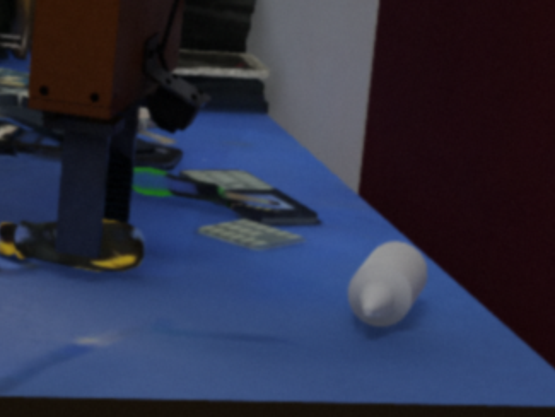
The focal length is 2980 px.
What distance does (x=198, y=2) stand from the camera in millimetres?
2112

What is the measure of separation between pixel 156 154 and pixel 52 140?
0.223 ft

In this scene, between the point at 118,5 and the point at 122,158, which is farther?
the point at 122,158

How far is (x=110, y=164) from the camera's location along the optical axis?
64.29 inches

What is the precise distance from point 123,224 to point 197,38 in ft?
1.721

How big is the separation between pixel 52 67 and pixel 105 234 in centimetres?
12.3

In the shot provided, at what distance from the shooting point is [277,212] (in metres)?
1.771

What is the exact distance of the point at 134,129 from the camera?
1.629 metres

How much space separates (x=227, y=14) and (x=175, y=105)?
542 millimetres

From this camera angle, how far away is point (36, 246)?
63.53 inches

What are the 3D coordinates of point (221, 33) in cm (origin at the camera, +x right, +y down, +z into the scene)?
(-4.0, -12.4, 211.9)

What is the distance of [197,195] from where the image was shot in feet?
5.863

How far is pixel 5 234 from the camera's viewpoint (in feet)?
5.310

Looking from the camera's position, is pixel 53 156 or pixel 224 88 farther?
pixel 224 88

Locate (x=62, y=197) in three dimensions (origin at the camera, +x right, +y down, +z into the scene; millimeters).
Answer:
(-114, -6, 1578)

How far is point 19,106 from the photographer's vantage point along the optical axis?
1.973m

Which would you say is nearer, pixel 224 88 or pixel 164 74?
pixel 164 74
